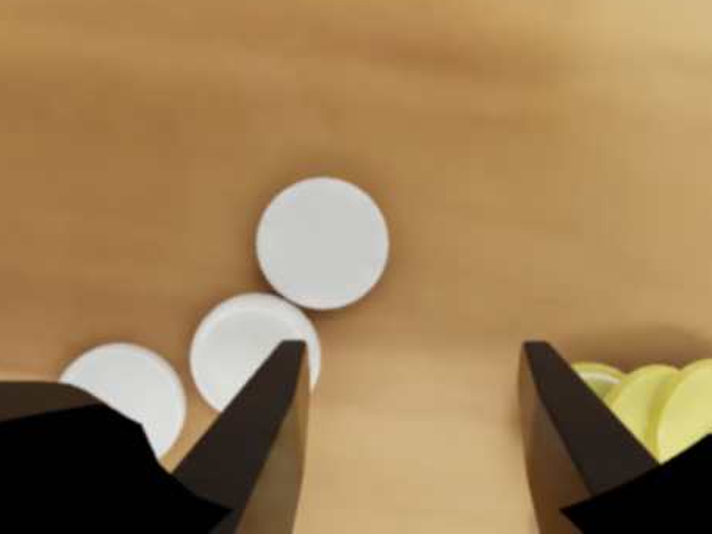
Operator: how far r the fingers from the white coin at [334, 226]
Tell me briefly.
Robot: The gap is 1.9 inches.
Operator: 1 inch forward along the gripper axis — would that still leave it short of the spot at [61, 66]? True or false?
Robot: true
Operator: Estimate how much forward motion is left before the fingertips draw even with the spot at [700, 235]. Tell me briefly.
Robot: Still 1.9 inches.
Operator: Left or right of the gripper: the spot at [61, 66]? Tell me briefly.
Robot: Left, no doubt.
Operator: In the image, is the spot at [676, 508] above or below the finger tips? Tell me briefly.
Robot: In the image, the spot at [676, 508] is below the finger tips.
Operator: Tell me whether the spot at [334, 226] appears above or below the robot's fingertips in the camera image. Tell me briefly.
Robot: In the camera image, the spot at [334, 226] is above the robot's fingertips.
